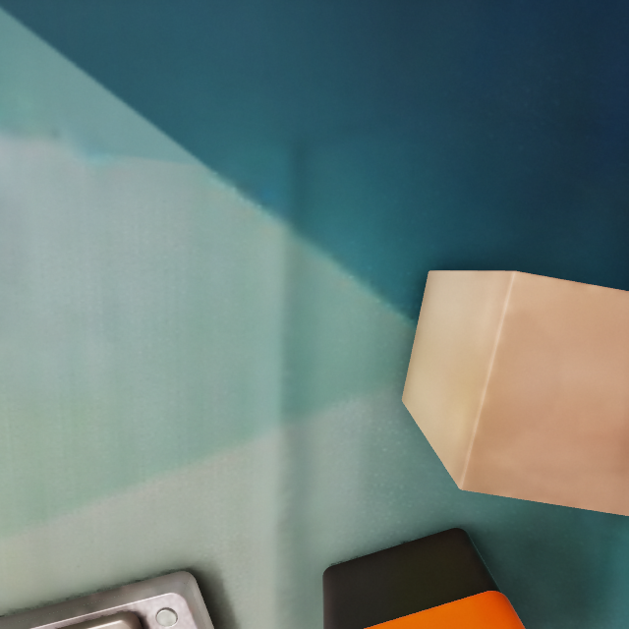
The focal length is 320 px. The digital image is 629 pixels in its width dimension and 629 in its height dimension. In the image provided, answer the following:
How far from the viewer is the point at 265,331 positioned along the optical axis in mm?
144

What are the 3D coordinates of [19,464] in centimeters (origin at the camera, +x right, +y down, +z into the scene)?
(-14.2, 7.2, 15.5)

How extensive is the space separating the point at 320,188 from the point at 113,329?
0.11m

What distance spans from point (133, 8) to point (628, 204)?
219 mm

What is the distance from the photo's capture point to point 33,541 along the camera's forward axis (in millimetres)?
160

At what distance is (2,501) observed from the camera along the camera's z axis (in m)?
0.16

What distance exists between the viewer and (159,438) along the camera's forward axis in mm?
152

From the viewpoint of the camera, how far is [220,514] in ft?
0.52

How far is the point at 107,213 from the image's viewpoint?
0.14m

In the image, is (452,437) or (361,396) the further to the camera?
(361,396)

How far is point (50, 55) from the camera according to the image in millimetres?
131

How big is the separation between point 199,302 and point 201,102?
3.26 inches

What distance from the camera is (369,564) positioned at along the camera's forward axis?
5.99 inches

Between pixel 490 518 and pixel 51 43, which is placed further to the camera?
pixel 490 518

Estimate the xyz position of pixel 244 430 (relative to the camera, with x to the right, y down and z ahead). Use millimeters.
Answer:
(-33, 55, 151)

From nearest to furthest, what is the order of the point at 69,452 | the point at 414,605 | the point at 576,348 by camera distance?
the point at 576,348 → the point at 414,605 → the point at 69,452

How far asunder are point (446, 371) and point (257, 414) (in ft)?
0.29

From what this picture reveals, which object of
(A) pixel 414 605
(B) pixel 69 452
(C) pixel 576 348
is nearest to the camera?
(C) pixel 576 348

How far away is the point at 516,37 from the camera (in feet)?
0.42

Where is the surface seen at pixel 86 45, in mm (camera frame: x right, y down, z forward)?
(-92, -109, 131)

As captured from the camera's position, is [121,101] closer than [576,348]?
No

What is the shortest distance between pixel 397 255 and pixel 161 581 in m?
0.19
